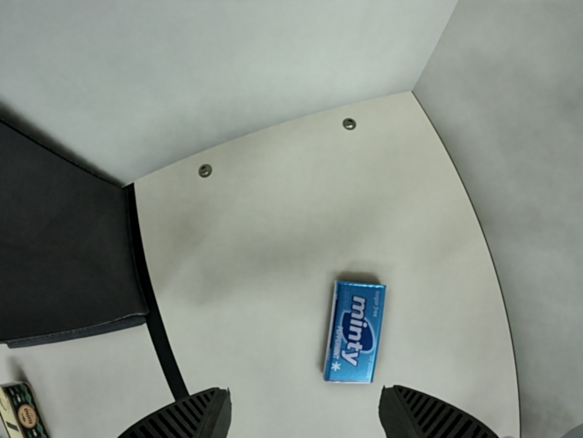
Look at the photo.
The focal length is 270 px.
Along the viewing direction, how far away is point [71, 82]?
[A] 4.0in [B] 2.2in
[A] 4.0in

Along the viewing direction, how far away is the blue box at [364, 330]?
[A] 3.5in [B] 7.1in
[B] 7.1in

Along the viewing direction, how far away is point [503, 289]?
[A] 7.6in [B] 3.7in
[A] 7.6in

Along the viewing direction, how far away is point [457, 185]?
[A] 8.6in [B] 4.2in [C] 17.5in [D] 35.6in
[A] 8.6in

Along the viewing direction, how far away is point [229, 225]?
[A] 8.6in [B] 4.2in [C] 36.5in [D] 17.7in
[A] 8.6in

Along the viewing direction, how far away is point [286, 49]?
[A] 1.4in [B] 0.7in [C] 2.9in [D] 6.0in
[D] 6.0in

